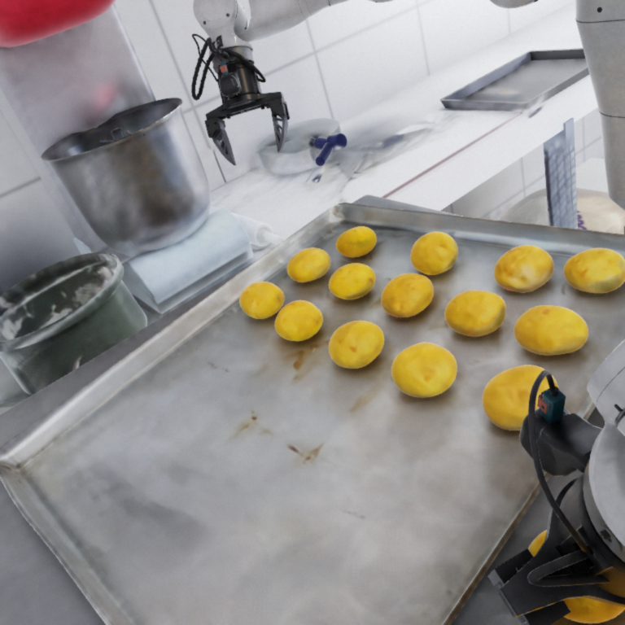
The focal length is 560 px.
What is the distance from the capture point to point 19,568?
1.961 ft

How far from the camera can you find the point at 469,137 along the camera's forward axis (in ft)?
4.97

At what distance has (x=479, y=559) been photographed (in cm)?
45.9

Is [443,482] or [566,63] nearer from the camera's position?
[443,482]

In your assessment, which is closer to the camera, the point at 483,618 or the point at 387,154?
the point at 483,618

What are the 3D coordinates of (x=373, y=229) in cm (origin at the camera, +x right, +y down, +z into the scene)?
(10.8, -14.8, 99.7)

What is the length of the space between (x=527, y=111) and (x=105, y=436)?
1.42 m

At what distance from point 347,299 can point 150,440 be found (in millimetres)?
338

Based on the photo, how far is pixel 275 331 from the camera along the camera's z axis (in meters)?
0.82

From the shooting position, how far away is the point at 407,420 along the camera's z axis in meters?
0.60

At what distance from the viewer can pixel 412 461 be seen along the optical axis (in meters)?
0.56

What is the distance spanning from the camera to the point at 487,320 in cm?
66.1

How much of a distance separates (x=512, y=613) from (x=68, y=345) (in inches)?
34.64

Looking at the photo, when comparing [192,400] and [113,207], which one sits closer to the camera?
[192,400]

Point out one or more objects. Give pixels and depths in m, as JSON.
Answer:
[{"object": "dark grey metal tray", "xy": [508, 92], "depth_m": 1.722}]

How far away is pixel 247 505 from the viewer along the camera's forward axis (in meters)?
0.57

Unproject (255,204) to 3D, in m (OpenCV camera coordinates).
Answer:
(-0.158, -0.302, 1.573)

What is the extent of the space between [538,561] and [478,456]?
8.66 inches
